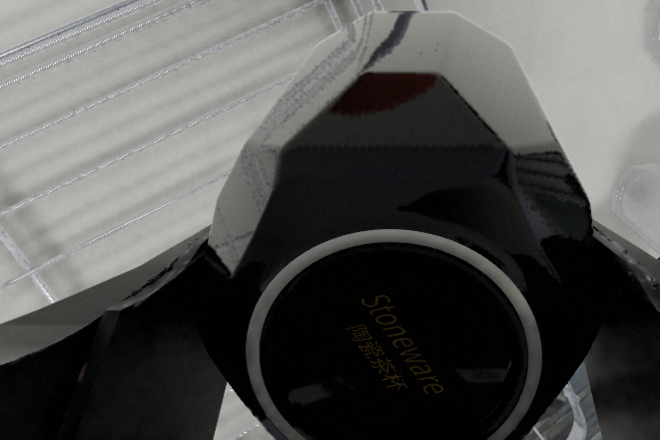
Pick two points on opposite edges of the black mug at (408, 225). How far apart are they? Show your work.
Actual size ≈ 6.9 cm
Endpoints: (211, 225), (593, 225)
Apparent size = 593 - 211 = 382 px
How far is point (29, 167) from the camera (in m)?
0.322
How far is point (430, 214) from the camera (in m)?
0.093
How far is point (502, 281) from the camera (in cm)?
9.3
